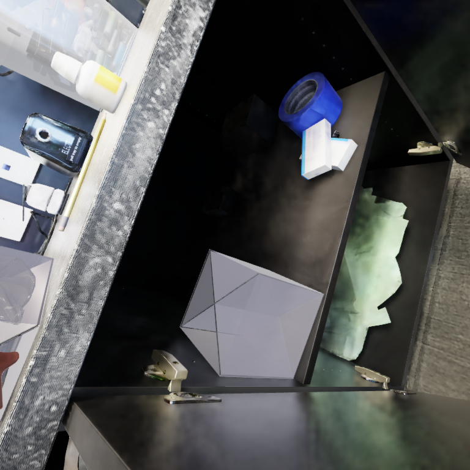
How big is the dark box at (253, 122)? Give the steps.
Physical size ≈ 14.8 cm
Edge pixels: (236, 150), (266, 104)
Size in pixels = √((266 − 236)² + (150 − 104)²) = 55 px
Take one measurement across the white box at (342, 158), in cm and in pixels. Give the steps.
Physical size ≈ 5.9 cm
Edge pixels: (342, 171), (344, 139)
Size in pixels = √((344 − 342)² + (171 − 139)²) = 32 px
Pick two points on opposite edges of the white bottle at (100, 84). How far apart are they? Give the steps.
Physical size ≈ 4.0 cm
Edge pixels: (91, 102), (108, 70)
Size in pixels = √((108 − 91)² + (102 − 70)²) = 36 px
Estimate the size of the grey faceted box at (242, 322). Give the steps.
Physical size ≈ 21.6 cm
Edge pixels: (188, 302), (305, 345)
Size in pixels = √((305 − 188)² + (345 − 302)²) = 125 px
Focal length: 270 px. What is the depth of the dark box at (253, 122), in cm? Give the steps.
Depth = focal length × physical size / size in pixels = 270 × 14.8 / 55 = 72.7 cm
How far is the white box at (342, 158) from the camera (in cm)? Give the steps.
Depth = focal length × physical size / size in pixels = 270 × 5.9 / 32 = 49.8 cm
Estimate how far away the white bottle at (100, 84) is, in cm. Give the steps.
Depth = focal length × physical size / size in pixels = 270 × 4.0 / 36 = 30.0 cm
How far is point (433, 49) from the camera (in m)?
0.384
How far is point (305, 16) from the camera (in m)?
0.455
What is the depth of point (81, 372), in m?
0.270
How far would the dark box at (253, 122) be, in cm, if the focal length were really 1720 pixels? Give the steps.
Depth = focal length × physical size / size in pixels = 1720 × 14.8 / 55 = 462.8 cm
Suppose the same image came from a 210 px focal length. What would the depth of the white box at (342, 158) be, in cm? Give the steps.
Depth = focal length × physical size / size in pixels = 210 × 5.9 / 32 = 38.7 cm
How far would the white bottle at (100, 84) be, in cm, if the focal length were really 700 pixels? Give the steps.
Depth = focal length × physical size / size in pixels = 700 × 4.0 / 36 = 77.8 cm
